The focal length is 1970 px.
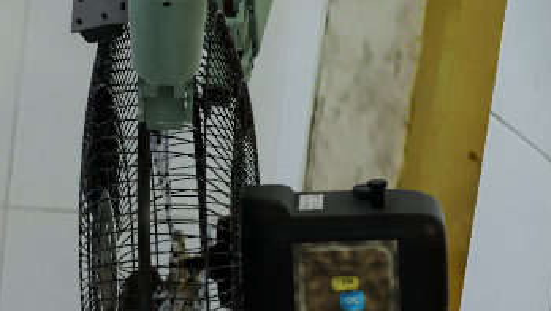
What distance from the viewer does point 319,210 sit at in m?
1.414

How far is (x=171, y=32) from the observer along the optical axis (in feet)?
3.551

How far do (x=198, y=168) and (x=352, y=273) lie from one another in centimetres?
28.4

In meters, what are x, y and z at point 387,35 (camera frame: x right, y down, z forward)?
(0.158, -0.169, 2.789)

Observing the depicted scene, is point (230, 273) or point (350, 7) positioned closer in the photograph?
point (230, 273)

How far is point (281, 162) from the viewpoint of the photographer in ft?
9.664

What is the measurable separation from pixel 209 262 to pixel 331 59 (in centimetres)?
136.8

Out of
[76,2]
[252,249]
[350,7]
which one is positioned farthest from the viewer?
[350,7]

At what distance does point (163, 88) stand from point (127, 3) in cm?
8.7

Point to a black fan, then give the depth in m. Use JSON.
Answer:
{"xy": [257, 262], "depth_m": 1.388}

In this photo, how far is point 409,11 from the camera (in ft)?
9.142

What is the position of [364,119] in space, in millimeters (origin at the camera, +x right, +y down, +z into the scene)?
(128, -51, 2815)

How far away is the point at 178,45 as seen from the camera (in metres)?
1.095

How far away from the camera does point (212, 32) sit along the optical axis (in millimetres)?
1364

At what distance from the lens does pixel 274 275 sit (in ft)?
4.563

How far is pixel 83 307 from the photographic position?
4.262 ft

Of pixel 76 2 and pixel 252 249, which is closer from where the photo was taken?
pixel 76 2

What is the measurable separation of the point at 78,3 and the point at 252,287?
313mm
